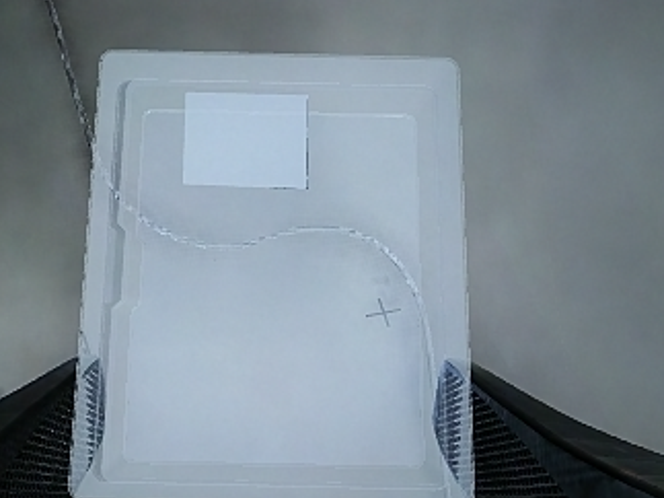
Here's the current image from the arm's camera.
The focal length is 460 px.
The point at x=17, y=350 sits 15 cm from the camera.
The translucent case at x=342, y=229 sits 11 cm from the camera.
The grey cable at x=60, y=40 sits 16 cm from the camera.
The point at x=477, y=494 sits 11 cm from the camera.
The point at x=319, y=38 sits 19 cm from the camera.
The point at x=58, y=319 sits 15 cm from the camera.
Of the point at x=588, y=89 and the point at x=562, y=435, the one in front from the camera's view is the point at x=562, y=435.
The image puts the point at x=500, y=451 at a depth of 10 cm.
